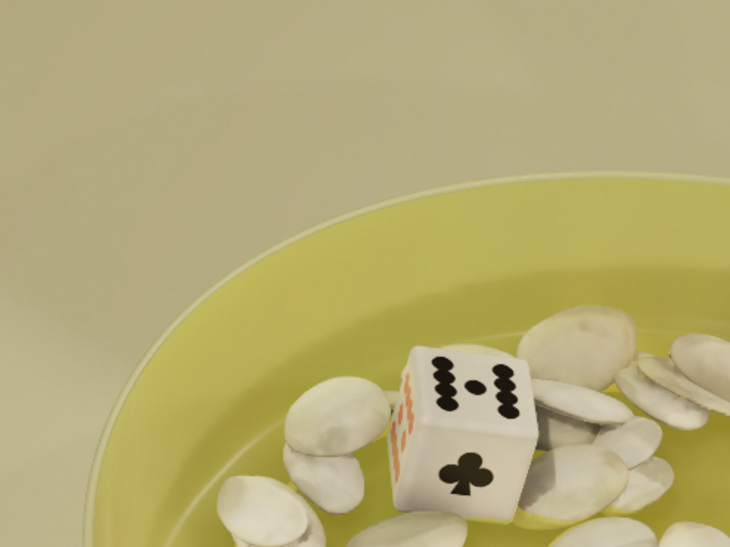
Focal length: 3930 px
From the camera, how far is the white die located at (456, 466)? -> 0.495 m
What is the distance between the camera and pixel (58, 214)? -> 0.541 m
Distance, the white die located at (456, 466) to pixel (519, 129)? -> 0.100 m
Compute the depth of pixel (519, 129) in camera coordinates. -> 0.583 m
